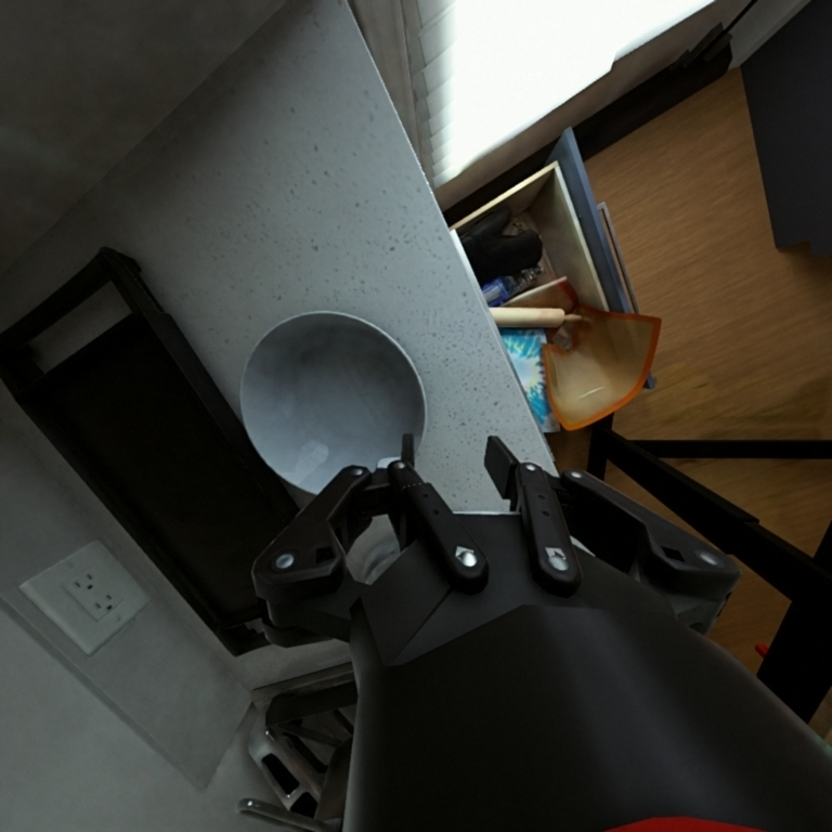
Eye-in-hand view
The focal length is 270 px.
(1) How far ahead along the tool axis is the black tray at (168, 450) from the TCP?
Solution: 6.2 in
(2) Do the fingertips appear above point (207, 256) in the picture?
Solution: no
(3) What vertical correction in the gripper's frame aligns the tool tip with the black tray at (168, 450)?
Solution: 2.9 in down
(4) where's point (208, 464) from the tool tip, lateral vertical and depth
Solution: 10.7 in to the left, 3.6 in down and 5.9 in forward
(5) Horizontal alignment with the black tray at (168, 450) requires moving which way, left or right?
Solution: left
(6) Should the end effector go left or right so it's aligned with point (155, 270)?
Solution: left
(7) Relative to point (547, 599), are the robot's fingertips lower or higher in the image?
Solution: higher
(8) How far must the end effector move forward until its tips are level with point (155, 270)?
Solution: 7.4 in
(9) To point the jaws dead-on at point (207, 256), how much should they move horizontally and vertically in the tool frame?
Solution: 9.2 in to the left and 5.6 in up
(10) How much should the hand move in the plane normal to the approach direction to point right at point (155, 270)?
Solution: 11.7 in to the left and 5.1 in up
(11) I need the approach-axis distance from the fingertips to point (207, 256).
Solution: 7.0 in
